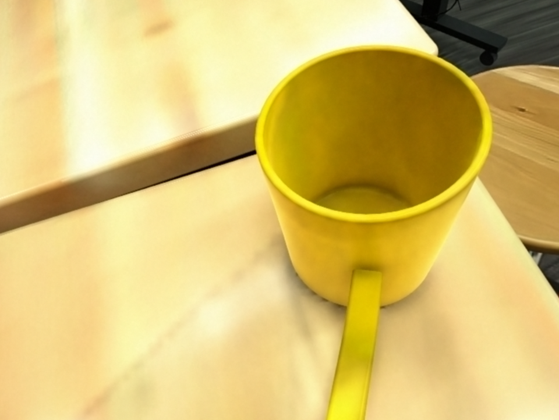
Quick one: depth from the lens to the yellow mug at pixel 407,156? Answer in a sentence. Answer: The z-distance from the camera to the yellow mug at pixel 407,156 is 229 mm.
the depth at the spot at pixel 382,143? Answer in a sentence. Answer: The spot at pixel 382,143 lies at roughly 232 mm from the camera.
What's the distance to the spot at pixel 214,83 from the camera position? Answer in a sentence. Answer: Seen from the camera, the spot at pixel 214,83 lies at a depth of 334 mm.
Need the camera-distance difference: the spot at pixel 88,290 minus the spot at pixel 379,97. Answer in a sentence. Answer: The range offset of the spot at pixel 88,290 beyond the spot at pixel 379,97 is 48 mm.
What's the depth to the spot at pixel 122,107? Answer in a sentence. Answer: In this image, the depth of the spot at pixel 122,107 is roughly 333 mm.
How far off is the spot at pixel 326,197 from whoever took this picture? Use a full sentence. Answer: The distance between the camera and the spot at pixel 326,197 comes out to 268 mm.
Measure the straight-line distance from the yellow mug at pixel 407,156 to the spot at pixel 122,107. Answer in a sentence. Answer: Going straight from the yellow mug at pixel 407,156 to the spot at pixel 122,107 covers 224 mm.
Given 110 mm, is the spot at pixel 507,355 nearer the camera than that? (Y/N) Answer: N
